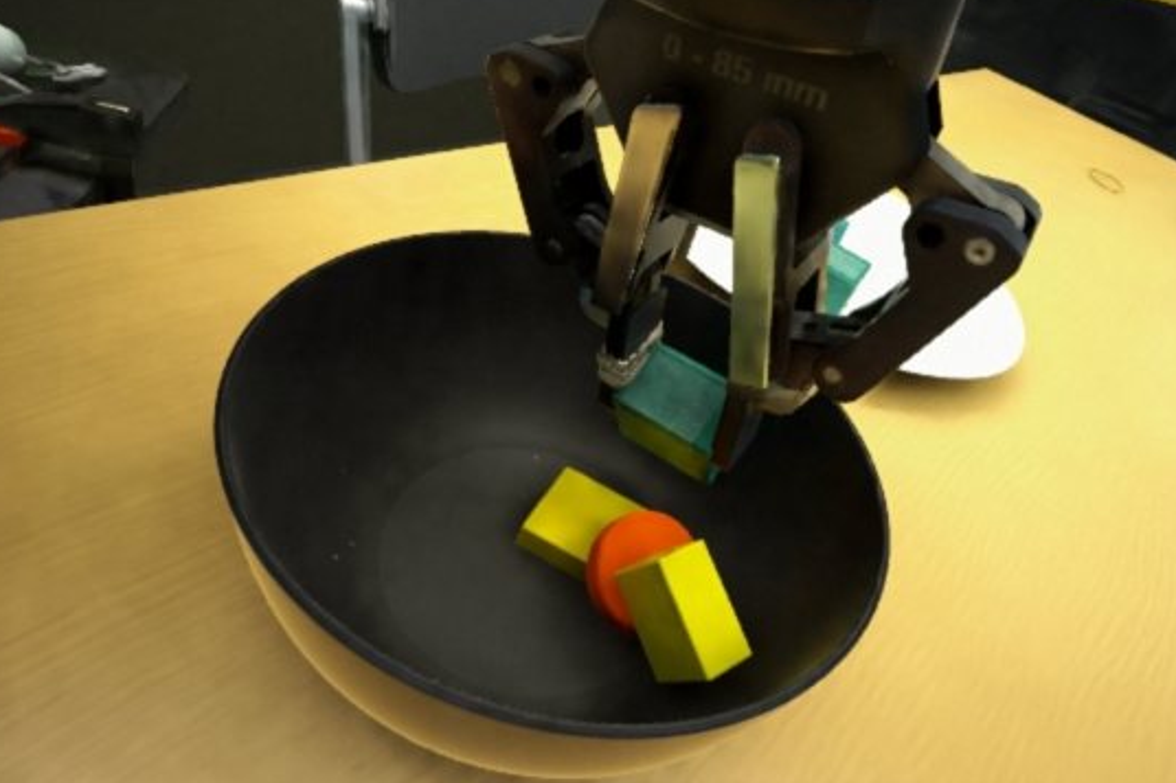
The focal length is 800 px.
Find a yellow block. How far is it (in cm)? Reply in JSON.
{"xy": [672, 613], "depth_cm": 20.4}
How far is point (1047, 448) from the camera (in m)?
0.390
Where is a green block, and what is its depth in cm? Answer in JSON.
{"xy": [672, 406], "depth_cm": 23.8}
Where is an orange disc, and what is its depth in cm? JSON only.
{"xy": [602, 564], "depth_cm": 22.6}
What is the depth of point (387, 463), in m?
0.254
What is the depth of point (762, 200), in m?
0.173
